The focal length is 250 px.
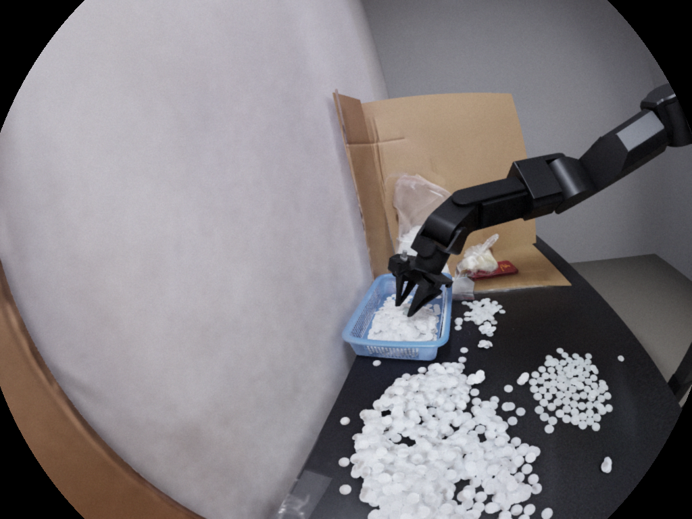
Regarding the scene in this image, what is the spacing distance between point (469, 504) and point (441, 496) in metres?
0.038

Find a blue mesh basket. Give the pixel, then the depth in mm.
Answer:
[381,286], 683 mm

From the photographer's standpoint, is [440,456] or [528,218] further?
[528,218]

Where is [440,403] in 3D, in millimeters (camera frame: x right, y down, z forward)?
(145, 221, 328)

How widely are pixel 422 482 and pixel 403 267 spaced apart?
0.311 meters

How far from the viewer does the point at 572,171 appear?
34.2 cm

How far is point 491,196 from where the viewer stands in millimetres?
393

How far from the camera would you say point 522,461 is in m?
0.195

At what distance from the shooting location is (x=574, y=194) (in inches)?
13.29

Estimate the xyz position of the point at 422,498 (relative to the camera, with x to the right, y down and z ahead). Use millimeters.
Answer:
(87, 273, 190)

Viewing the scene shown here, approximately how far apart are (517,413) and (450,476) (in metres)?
0.143

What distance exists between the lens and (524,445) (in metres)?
0.216

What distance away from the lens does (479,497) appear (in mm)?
177

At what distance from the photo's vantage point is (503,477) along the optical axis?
0.184m

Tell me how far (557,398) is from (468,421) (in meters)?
0.157

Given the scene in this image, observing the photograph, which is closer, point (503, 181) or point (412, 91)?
point (503, 181)

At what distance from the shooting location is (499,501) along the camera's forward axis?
15.8cm

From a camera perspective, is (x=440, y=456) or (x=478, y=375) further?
(x=478, y=375)
